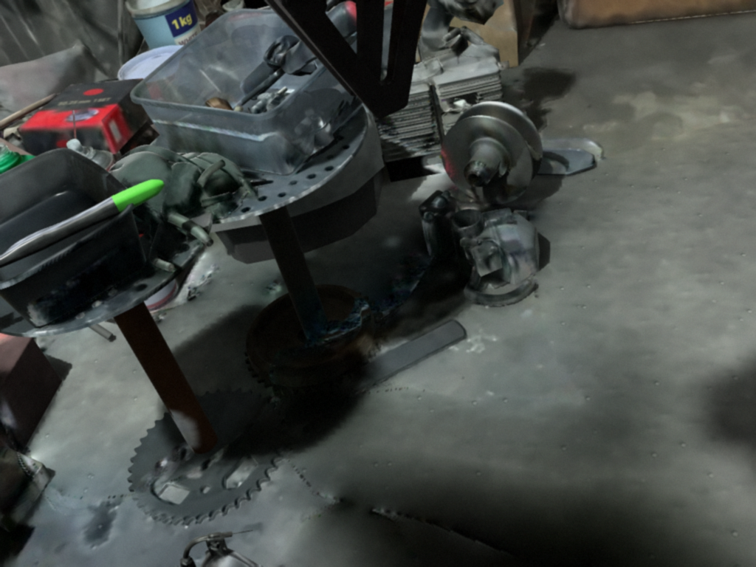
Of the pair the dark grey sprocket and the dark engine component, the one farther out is the dark engine component.
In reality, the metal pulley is 109mm wide.
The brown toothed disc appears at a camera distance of 896mm.
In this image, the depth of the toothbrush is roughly 560mm.
